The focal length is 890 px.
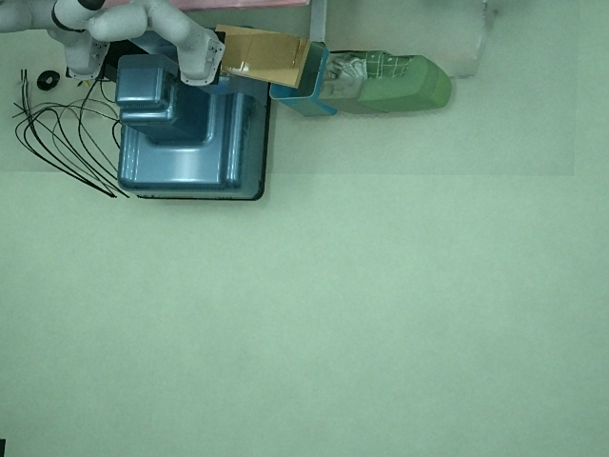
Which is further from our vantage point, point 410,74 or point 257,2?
point 410,74

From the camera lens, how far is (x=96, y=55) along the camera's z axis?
3480 millimetres

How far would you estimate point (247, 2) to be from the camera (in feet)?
10.976

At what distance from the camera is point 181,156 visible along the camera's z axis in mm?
3755

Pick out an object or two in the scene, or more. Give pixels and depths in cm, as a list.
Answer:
- flat carton (259,46): 363.3 cm
- tub (328,85): 362.5 cm

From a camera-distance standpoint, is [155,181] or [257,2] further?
[155,181]

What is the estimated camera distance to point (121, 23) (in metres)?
2.865

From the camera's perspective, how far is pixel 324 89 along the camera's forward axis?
11.923ft

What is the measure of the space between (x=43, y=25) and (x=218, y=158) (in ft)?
2.899

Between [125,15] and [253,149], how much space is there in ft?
3.320

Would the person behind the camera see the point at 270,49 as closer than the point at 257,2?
No

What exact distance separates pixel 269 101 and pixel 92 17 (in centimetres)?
118.4

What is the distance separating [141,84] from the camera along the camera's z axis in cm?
341.5

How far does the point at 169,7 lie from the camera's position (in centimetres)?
301.7

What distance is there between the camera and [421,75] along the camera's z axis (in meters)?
3.544

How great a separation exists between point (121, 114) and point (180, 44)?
18.89 inches

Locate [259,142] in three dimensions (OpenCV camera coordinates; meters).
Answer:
(-0.194, -0.369, 3.810)

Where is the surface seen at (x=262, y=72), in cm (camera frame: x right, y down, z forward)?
(-17.2, -63.3, 361.4)
